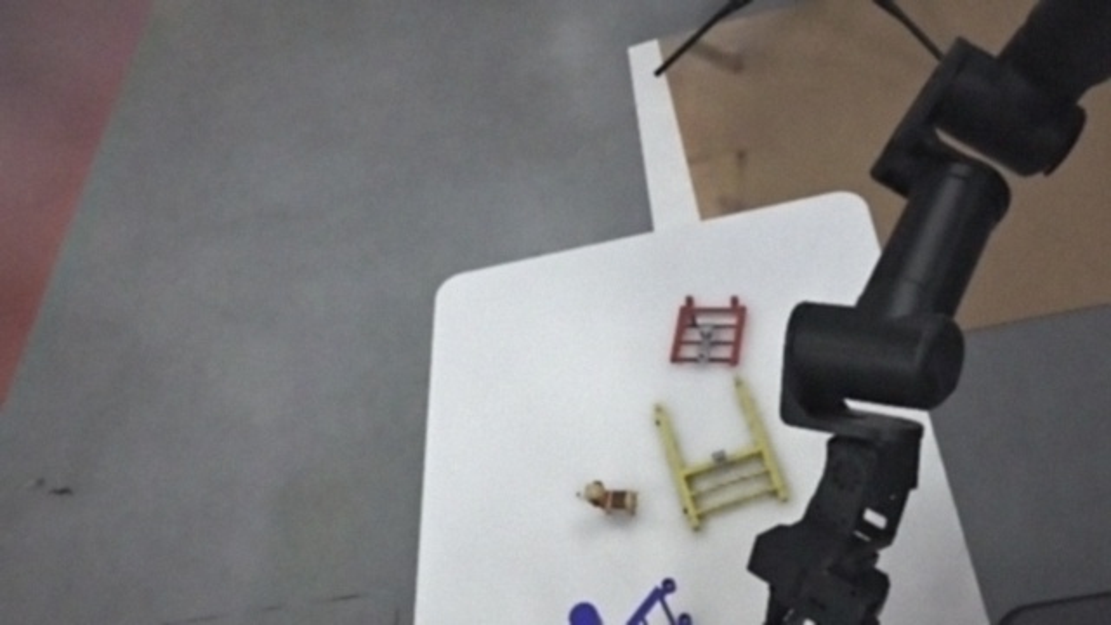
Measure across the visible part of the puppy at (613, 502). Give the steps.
Real span: about 6.9 cm
Opposite edges: (576, 494), (636, 507)
Span in the image = sqrt((636 - 576)^2 + (507 - 494)^2) = 61 px
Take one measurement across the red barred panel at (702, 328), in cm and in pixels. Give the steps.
Real span: about 8.5 cm
Opposite edges: (675, 327), (742, 331)
Span in the image = sqrt((742 - 675)^2 + (331 - 327)^2) = 67 px
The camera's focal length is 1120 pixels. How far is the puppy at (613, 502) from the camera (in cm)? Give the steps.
Depth = focal length * real span / span in the image = 1120 * 6.9 / 61 = 126.7 cm
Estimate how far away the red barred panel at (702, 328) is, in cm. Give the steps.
Depth = focal length * real span / span in the image = 1120 * 8.5 / 67 = 142.1 cm
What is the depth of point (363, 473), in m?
2.460
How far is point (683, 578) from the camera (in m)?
1.204
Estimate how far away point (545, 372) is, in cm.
144.0
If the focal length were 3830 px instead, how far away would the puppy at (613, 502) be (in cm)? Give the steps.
Depth = focal length * real span / span in the image = 3830 * 6.9 / 61 = 433.2 cm
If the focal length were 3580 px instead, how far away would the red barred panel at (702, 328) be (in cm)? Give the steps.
Depth = focal length * real span / span in the image = 3580 * 8.5 / 67 = 454.2 cm
